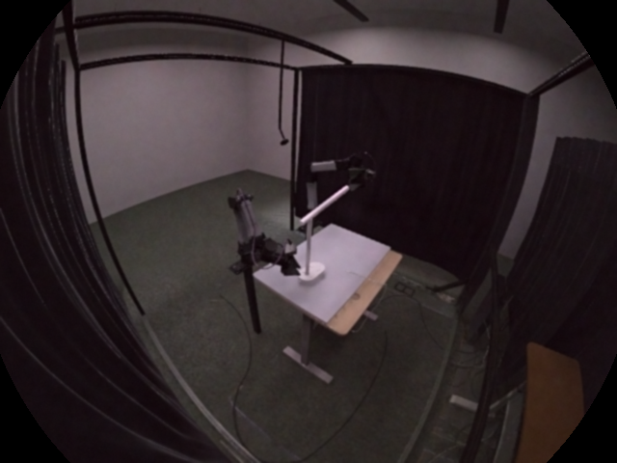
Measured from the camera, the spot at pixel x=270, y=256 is 99 cm away.
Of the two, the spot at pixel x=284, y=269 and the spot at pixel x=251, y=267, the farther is the spot at pixel x=251, y=267.
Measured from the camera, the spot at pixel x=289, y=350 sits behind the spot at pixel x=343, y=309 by 41 cm.
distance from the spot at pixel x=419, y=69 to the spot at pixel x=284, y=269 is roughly 178 cm
